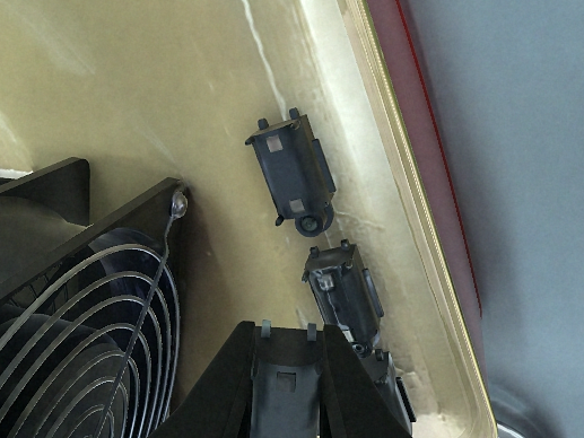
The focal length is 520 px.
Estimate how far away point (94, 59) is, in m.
0.158
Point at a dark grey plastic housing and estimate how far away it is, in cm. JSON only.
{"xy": [337, 305], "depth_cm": 14.7}
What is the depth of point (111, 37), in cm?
15.5
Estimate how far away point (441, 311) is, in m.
0.156
